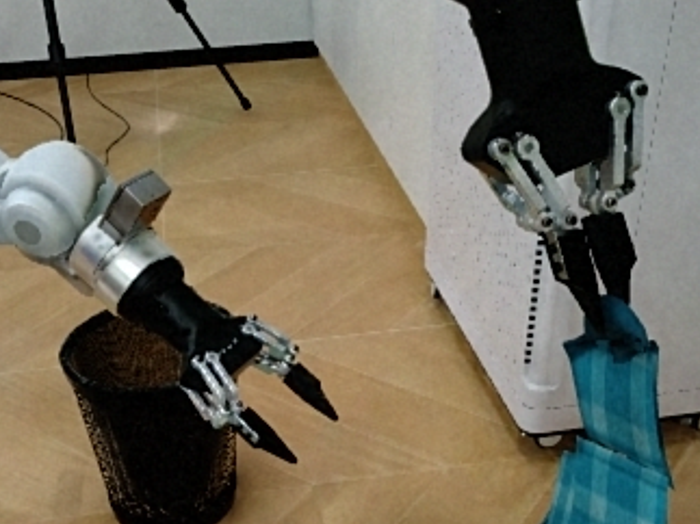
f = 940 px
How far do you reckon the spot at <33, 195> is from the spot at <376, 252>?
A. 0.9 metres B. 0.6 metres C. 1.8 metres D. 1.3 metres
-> D. 1.3 metres
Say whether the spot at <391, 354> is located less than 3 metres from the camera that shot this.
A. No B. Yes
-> B. Yes
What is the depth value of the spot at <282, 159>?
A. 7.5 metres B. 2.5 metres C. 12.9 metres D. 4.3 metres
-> B. 2.5 metres
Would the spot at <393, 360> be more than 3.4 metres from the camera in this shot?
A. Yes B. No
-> B. No
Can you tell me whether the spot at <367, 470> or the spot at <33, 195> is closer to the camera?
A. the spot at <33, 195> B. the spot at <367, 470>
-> A. the spot at <33, 195>
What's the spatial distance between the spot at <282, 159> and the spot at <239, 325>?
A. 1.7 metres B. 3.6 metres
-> A. 1.7 metres
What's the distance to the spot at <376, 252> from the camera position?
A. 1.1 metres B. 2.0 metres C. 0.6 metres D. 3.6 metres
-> B. 2.0 metres
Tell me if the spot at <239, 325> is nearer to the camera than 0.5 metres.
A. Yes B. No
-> B. No
